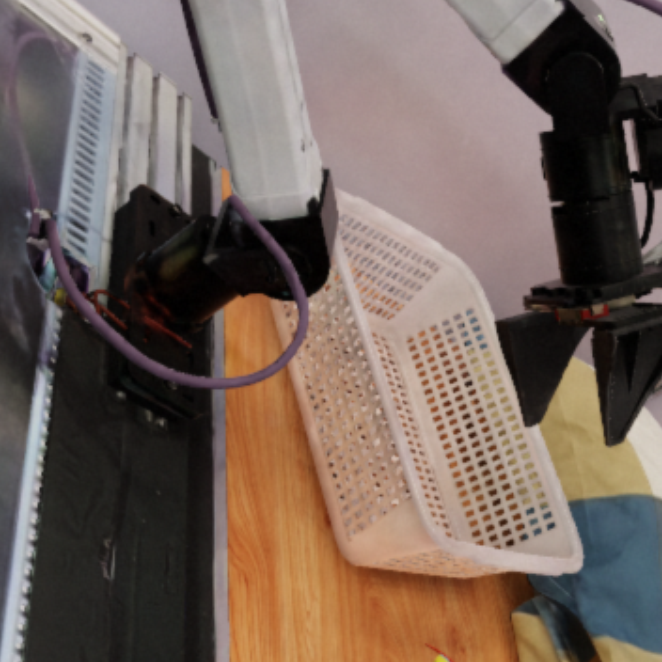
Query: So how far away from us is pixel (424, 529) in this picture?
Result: Around 79.4 centimeters.
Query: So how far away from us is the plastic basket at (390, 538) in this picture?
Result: Around 82.1 centimeters.
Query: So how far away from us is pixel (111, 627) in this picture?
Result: Around 64.8 centimeters.
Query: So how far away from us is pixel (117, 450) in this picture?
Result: Around 72.4 centimeters.
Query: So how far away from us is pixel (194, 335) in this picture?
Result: Around 81.3 centimeters.
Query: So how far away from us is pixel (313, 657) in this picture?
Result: Around 77.4 centimeters.
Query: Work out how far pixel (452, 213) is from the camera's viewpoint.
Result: Approximately 120.4 centimeters.
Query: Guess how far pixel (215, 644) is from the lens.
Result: The camera is 72.5 centimeters from pixel (215, 644).
